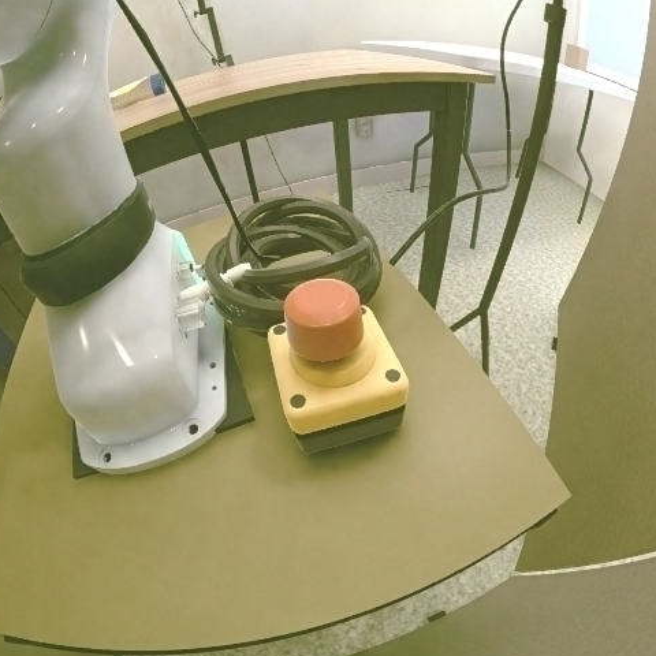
From where the picture was taken, the emergency stop button at pixel column 336, row 316 is about 16.5 cm away.
From where the picture was taken, pixel column 261, row 242 is about 28.9 cm away.
From where the picture was taken, pixel column 563, row 357 is about 80.4 cm away.
